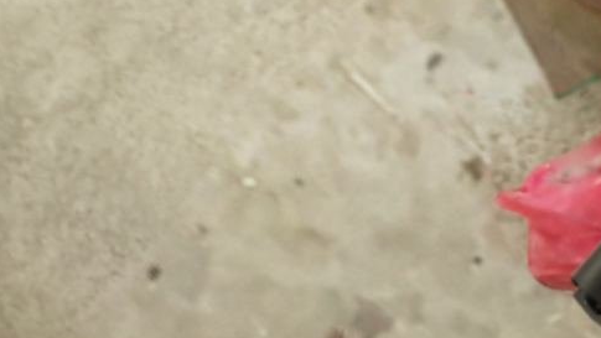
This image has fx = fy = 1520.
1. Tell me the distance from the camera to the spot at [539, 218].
~1.57 m
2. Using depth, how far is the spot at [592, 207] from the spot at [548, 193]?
~0.05 m
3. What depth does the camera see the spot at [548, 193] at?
~1.57 m
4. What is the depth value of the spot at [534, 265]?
~1.62 m
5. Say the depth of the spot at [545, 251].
~1.59 m
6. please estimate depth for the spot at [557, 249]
~1.58 m
